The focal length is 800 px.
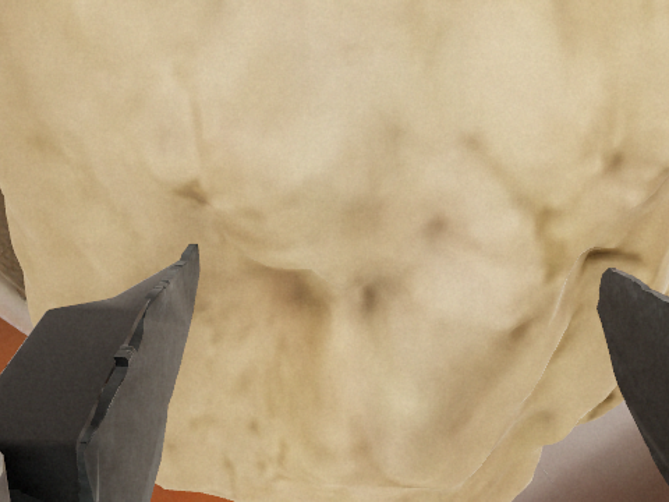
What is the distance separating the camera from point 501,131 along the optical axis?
135 mm

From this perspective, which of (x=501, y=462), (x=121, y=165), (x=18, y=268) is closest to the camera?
(x=121, y=165)

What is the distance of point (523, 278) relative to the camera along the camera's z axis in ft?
0.433

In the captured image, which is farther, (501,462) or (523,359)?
(501,462)

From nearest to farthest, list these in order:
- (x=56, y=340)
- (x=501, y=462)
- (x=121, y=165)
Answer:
(x=56, y=340)
(x=121, y=165)
(x=501, y=462)

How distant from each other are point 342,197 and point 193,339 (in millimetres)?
42

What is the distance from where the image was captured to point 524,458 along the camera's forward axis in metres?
0.168

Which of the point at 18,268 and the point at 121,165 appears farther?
the point at 18,268

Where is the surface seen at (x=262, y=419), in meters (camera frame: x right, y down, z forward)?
(-0.013, 0.031, 0.146)

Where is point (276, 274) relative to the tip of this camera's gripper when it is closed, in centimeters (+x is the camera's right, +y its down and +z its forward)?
(-2.0, 0.1, 1.3)

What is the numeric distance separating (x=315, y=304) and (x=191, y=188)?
0.033 meters

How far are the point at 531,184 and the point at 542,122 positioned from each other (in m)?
0.011

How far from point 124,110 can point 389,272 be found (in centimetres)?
5.1

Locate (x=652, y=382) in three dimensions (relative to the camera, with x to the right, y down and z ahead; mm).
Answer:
(42, 17, 104)

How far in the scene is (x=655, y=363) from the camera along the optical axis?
10.3 cm

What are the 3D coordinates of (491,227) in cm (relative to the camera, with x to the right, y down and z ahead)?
(2.6, -0.4, 13.3)

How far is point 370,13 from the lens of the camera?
13.4 centimetres

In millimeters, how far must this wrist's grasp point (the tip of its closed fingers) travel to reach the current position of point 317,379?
25

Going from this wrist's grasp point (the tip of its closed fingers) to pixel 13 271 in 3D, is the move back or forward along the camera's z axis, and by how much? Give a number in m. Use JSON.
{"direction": "forward", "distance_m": 0.075}

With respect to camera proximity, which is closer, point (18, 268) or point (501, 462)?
point (501, 462)

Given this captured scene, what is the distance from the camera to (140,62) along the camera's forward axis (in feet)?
0.412

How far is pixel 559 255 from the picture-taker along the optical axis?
0.136m

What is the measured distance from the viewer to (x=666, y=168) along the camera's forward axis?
14.0 cm

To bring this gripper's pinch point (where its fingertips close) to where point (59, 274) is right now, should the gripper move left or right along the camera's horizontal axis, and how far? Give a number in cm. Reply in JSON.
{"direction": "left", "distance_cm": 5.7}

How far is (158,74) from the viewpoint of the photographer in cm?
12.6

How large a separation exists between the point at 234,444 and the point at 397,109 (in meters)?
0.068

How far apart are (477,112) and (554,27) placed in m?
0.023
